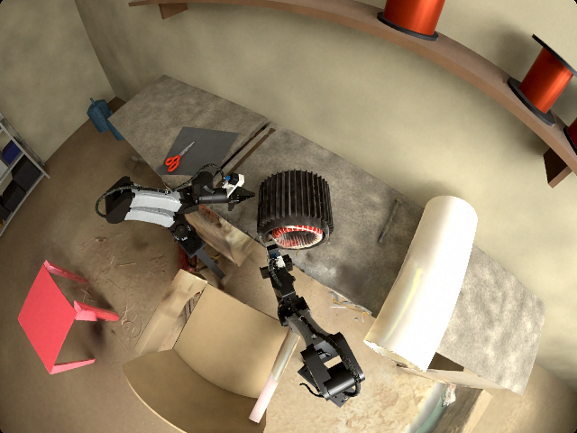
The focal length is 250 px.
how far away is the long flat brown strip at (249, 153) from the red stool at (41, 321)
approx. 1.737 meters
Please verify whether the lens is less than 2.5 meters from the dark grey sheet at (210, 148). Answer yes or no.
yes
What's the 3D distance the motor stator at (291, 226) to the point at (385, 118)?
approx. 0.558 meters
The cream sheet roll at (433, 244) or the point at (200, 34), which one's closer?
the cream sheet roll at (433, 244)
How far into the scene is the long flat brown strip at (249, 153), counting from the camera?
approx. 1.153 meters
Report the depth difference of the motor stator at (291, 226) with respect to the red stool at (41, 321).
approx. -0.160 meters
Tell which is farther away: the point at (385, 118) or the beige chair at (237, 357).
the beige chair at (237, 357)
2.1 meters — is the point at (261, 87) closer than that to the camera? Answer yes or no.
yes
